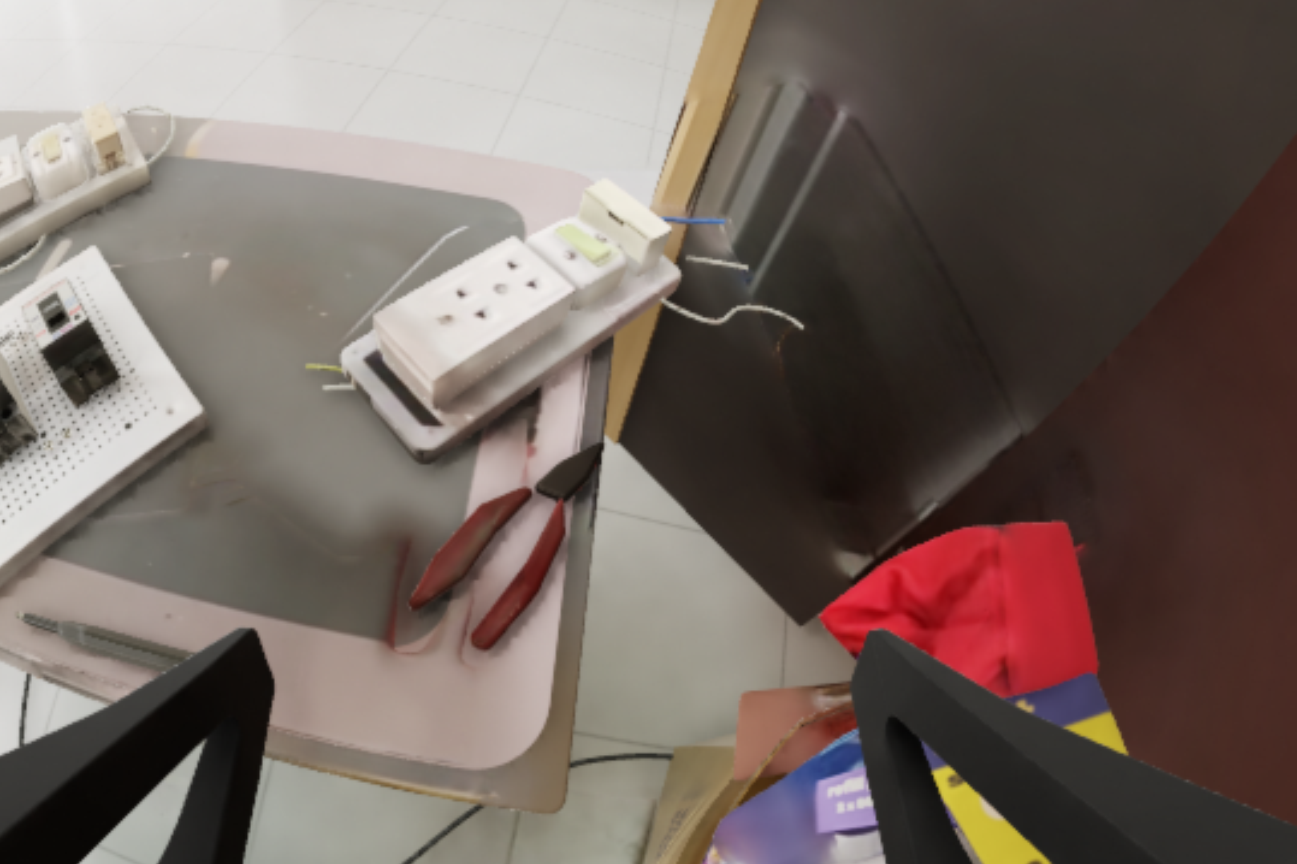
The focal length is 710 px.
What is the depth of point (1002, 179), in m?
0.428
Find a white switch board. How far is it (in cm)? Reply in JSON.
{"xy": [484, 364], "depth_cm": 34.4}
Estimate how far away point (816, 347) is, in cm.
65.2
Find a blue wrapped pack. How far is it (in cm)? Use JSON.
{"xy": [788, 843], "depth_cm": 37.5}
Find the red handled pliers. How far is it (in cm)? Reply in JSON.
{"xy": [528, 583], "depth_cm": 31.2}
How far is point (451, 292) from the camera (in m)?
0.343
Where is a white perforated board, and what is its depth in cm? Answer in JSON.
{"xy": [25, 405], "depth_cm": 28.7}
